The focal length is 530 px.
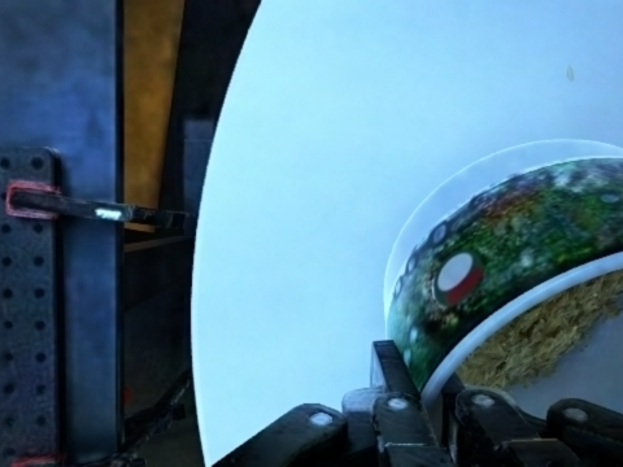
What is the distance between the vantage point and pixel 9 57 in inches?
16.52

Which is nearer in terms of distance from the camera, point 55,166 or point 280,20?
point 280,20

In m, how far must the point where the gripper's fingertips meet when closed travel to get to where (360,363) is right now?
0.096

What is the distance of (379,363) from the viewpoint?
0.148m

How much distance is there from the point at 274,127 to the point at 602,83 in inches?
6.27

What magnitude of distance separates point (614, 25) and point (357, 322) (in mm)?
188

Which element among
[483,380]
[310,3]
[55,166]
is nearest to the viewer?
[483,380]

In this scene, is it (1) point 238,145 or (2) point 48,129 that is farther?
(2) point 48,129

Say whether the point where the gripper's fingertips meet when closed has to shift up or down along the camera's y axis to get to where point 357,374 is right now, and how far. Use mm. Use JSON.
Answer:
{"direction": "down", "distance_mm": 27}

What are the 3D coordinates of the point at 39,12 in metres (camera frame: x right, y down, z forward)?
(-0.217, -0.176, 0.419)

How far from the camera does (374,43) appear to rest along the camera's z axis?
254 millimetres

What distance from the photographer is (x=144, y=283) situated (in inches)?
28.85

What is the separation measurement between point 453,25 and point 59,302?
1.149ft

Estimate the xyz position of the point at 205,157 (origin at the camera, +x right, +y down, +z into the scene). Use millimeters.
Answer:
(-251, -179, 1247)

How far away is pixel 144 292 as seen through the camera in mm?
733

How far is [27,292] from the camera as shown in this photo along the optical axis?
0.413 meters

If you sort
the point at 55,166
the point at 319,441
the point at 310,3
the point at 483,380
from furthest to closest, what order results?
the point at 55,166 → the point at 310,3 → the point at 483,380 → the point at 319,441

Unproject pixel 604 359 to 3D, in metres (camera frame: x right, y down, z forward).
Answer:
(0.119, 0.051, 0.216)

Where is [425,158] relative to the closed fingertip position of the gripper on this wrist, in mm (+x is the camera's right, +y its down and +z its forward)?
(27, -78, 90)

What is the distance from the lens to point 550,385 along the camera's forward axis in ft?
0.722

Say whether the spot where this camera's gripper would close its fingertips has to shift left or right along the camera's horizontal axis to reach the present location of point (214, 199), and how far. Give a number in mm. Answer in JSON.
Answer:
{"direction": "left", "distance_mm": 75}

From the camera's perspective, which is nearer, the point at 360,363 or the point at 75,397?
the point at 360,363

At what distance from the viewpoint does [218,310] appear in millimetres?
259

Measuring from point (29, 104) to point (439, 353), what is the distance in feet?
1.348

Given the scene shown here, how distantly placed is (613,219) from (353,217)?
144 millimetres

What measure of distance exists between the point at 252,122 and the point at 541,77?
0.141 m

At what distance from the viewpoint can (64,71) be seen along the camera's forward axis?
0.420 metres
